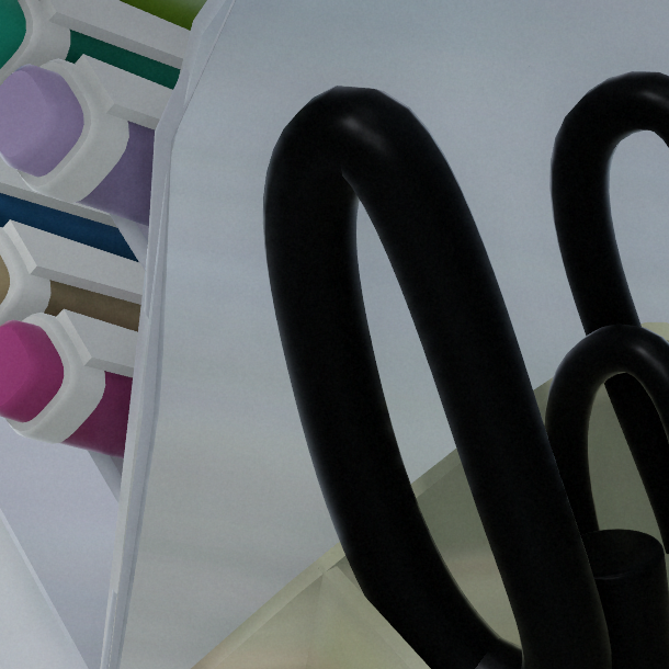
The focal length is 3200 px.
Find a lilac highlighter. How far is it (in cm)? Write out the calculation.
Pixel: (59, 110)
Edges: (57, 198), (98, 60)
Span in the image = √((98 − 57)² + (198 − 60)²) = 144 px
Physical span ≈ 1.7 cm
Depth = focal length × physical span / span in the image = 3200 × 1.7 / 144 = 37.8 cm
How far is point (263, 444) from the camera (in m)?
0.42
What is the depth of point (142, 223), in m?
0.39
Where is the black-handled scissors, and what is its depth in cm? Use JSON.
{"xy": [550, 570], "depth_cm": 36.3}
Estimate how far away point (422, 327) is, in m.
0.35
